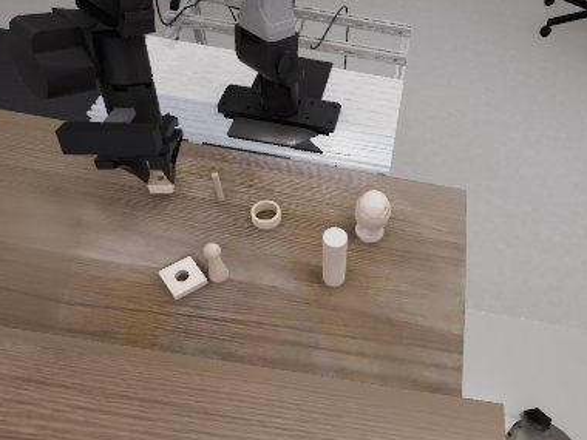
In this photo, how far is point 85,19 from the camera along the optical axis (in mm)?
501

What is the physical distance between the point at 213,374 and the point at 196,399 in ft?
0.075

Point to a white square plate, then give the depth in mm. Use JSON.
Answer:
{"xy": [169, 274], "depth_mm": 599}

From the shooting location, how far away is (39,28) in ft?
1.552

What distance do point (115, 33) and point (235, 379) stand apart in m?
0.375

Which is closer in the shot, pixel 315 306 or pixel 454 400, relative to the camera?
pixel 454 400

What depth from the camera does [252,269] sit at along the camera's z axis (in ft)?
2.001

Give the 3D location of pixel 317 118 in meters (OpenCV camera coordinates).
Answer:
(0.047, -0.167, 0.782)

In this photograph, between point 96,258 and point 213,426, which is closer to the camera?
point 213,426

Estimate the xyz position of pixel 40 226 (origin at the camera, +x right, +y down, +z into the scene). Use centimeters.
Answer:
(-32.3, 1.3, 66.6)

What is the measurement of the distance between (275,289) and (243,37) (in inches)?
14.45

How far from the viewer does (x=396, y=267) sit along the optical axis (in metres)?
0.602

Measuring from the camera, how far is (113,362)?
1.305ft

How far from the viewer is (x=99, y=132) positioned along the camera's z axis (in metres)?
0.499

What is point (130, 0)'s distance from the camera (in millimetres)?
488

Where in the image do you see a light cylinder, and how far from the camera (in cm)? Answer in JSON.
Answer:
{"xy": [334, 272], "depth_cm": 56.0}

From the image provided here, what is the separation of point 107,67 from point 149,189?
0.615 ft

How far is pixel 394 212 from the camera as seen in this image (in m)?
0.664

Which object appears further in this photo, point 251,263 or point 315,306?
point 251,263
